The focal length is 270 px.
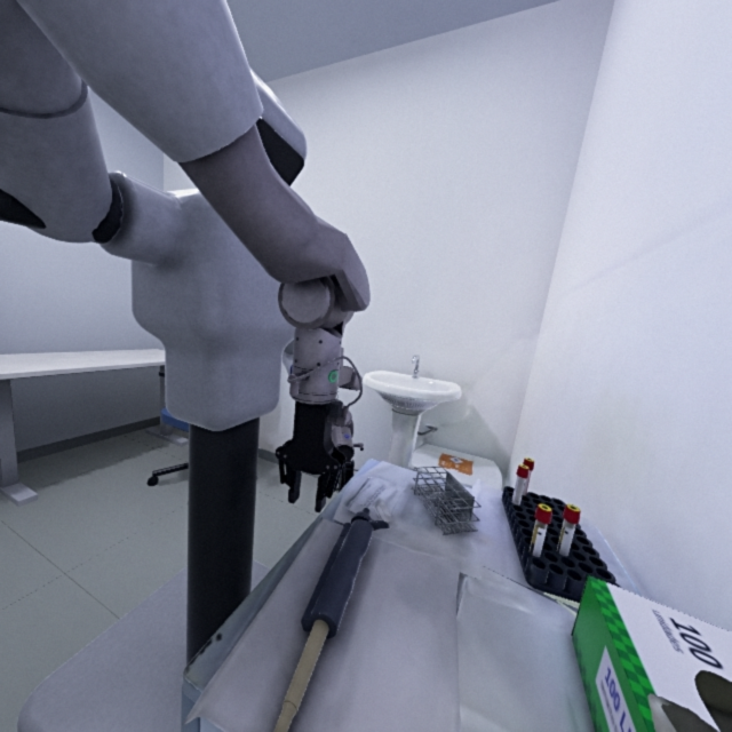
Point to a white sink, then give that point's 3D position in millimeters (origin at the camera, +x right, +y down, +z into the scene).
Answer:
(395,389), at (128, 103, 1184)

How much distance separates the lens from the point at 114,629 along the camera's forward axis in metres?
0.667

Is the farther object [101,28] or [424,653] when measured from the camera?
[424,653]

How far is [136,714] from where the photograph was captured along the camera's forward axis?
0.534 meters

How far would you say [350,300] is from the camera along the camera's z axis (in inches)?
11.37

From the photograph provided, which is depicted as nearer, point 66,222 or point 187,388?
point 66,222

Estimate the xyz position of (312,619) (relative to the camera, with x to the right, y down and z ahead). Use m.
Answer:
(-0.047, 0.226, 0.239)

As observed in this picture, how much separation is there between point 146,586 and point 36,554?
52.5cm

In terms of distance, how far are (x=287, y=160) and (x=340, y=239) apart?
0.315 m

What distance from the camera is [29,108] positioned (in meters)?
0.183

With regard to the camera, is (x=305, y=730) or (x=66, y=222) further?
(x=66, y=222)

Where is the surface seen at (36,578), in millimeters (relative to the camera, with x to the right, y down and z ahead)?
(-1237, 795, 1008)

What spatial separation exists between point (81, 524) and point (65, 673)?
97.4cm

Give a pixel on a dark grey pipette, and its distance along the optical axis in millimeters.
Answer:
[355, 534], 329 millimeters

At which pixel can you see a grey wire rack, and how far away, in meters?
(463, 504), 0.429 meters

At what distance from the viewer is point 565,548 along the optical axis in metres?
0.336

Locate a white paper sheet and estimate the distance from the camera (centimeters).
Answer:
(430, 539), 37.0 centimeters

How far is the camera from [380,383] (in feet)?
4.028

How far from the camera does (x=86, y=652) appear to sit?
0.618m

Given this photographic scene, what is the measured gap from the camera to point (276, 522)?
1413 mm

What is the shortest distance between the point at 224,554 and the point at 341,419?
18.06 inches
